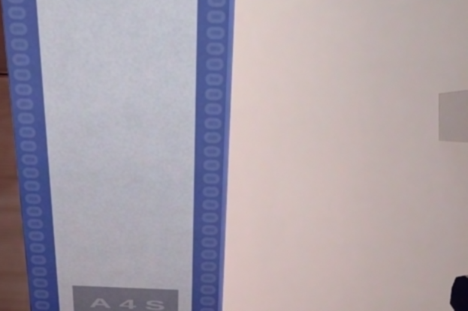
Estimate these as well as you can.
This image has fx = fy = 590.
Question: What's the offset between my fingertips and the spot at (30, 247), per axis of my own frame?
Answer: left: 0.028 m, up: 0.003 m, forward: 0.014 m

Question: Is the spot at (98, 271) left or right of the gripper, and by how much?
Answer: left: 0.016 m

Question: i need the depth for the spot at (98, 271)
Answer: 0.104 m

